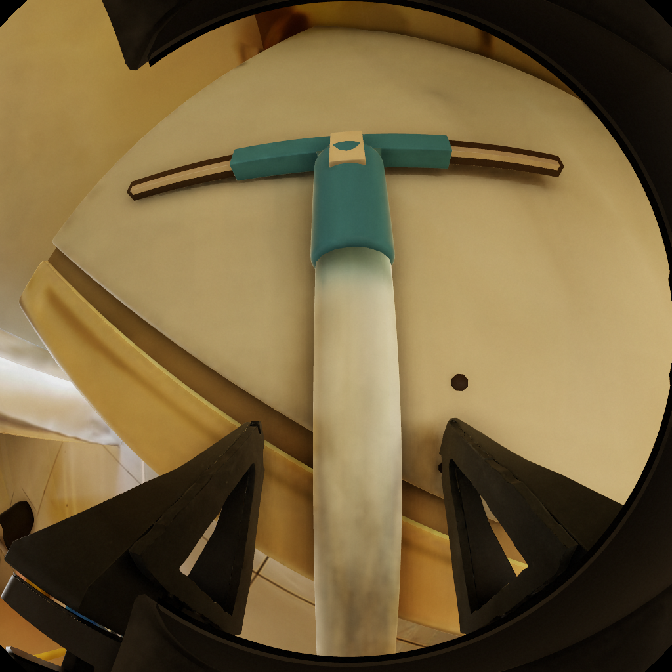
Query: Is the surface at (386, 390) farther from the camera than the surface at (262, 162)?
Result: nope
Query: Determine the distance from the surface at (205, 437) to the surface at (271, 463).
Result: 0.028 metres
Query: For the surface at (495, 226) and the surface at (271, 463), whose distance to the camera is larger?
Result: the surface at (495, 226)
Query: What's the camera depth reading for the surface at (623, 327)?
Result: 0.112 metres
